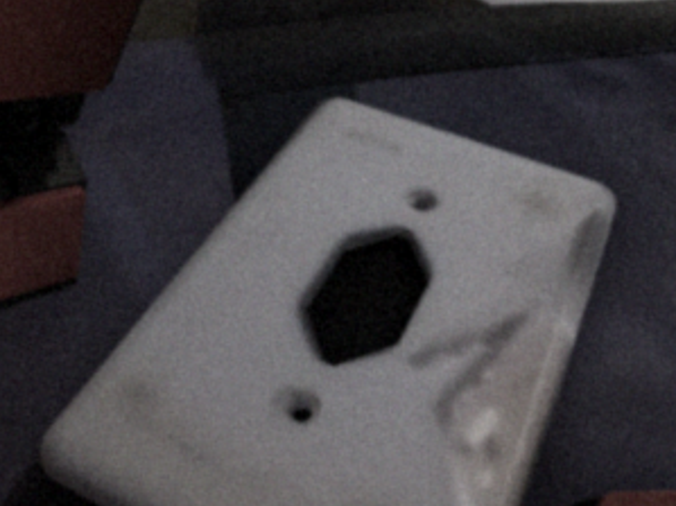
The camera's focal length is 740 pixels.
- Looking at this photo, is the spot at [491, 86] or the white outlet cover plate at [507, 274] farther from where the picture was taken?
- the spot at [491, 86]
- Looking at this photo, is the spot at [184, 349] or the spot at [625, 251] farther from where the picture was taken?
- the spot at [625, 251]
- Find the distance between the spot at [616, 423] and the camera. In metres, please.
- 0.146 meters
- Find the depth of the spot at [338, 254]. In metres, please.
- 0.164 meters
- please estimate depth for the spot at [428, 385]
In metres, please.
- 0.144 meters
